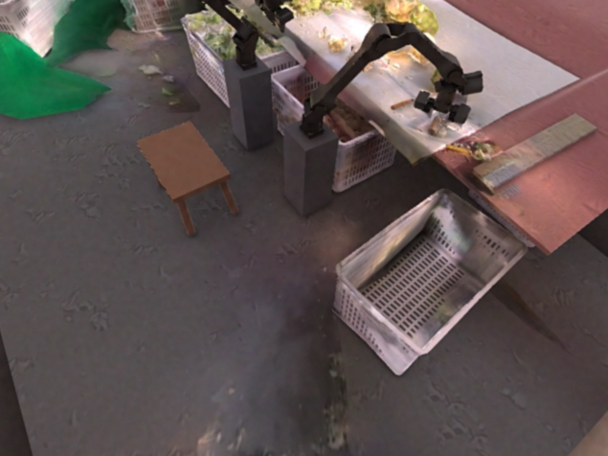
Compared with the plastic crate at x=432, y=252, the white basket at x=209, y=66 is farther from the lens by 0.5 m.
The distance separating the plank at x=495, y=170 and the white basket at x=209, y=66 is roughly 1.4 m.
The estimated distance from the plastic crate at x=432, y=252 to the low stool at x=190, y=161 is 1.0 m.
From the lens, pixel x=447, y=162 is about 1.2 m away.
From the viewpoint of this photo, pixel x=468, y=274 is 1.4 m away.
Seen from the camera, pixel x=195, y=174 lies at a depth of 1.4 m.
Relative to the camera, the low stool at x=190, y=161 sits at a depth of 1.4 m.
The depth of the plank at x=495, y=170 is 1.2 m.
